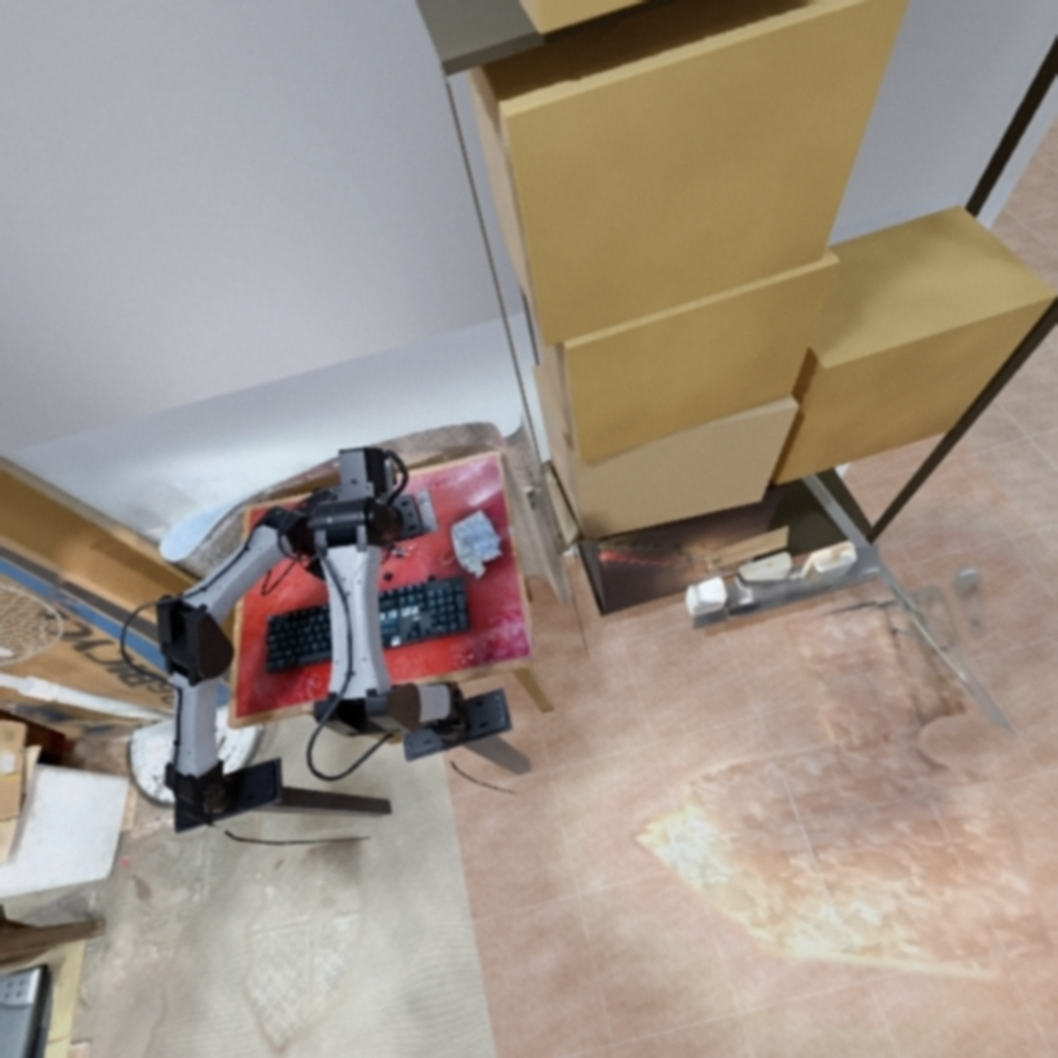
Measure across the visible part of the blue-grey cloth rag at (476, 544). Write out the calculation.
True size ≈ 10.2 cm
Opposite edges: (457, 557), (494, 533)
Size in pixels = √((494 - 457)² + (557 - 533)²) = 44 px
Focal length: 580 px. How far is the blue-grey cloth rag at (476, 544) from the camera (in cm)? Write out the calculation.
Depth = focal length · true size / size in pixels = 580 · 10.2 / 44 = 134.5 cm
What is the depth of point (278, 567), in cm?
135.0
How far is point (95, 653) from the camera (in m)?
1.624
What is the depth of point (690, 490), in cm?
119.4
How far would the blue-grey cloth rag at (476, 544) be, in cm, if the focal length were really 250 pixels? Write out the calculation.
Depth = focal length · true size / size in pixels = 250 · 10.2 / 44 = 58.0 cm
